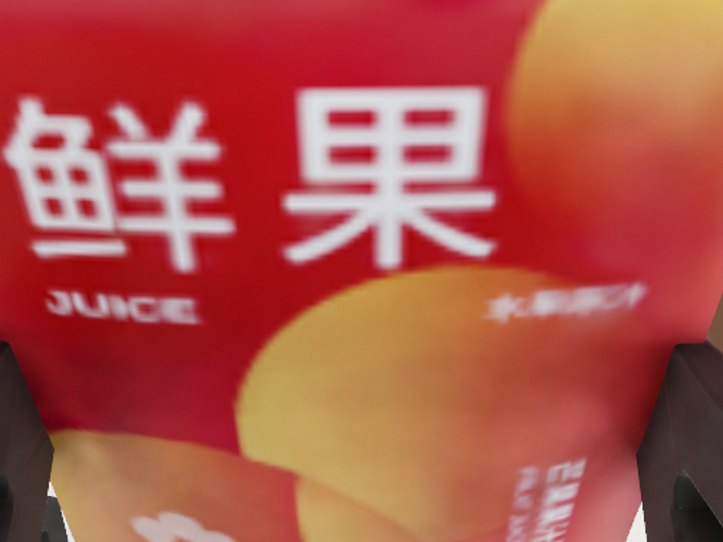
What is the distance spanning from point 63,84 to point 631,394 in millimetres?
59

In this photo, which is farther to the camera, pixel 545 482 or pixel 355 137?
pixel 545 482

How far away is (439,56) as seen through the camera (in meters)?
0.068

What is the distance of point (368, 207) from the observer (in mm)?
76

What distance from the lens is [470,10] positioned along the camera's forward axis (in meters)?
0.065

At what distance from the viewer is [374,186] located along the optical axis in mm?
74

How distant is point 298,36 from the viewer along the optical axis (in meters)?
0.067

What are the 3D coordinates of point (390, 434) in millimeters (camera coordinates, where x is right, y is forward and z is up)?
(3, 92, -16)

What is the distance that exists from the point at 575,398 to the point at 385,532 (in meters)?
0.026

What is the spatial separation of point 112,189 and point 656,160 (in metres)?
0.042

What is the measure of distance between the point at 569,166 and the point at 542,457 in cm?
3.6

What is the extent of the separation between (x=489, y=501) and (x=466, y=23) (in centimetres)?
5.4

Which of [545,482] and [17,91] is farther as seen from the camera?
[545,482]

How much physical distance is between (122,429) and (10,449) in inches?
0.41

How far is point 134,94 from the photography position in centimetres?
7.0

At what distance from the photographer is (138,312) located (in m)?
0.083

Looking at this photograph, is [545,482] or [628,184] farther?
[545,482]

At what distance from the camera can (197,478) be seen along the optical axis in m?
0.098

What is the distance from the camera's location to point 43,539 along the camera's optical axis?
16.60 inches

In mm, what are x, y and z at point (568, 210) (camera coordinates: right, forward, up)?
(16, 76, 5)

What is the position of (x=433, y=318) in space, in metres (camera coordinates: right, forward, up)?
(0.006, 0.083, -0.004)
